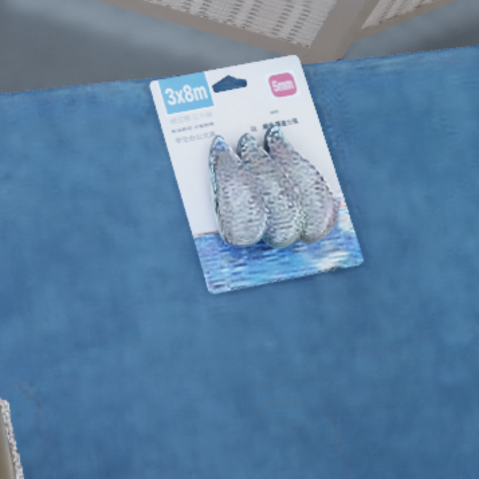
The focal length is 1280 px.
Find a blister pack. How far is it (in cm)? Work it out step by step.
Position in the image: (252, 145)
Endpoints: (226, 67), (286, 278)
Span in pixels = √((286 - 226)² + (278 - 67)²) = 219 px
Physical span ≈ 17.1 cm
Distance = focal length · physical span / span in pixels = 1280 · 17.1 / 219 = 99.9 cm
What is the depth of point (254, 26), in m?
1.77
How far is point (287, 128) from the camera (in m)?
0.98
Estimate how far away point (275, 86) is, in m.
1.00
